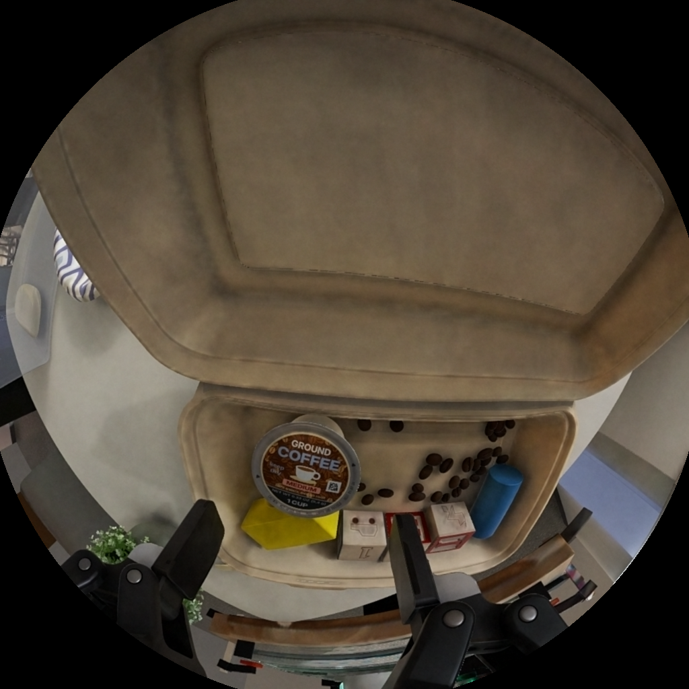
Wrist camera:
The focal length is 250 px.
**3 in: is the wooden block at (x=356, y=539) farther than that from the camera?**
yes

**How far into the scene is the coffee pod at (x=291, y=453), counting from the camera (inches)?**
~3.8 in

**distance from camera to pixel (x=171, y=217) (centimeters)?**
~5.7 cm

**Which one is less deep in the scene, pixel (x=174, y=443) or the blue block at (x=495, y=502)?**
the blue block at (x=495, y=502)

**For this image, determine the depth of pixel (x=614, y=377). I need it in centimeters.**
~7.7 cm

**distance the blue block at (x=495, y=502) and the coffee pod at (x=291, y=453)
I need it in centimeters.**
~15.0 cm

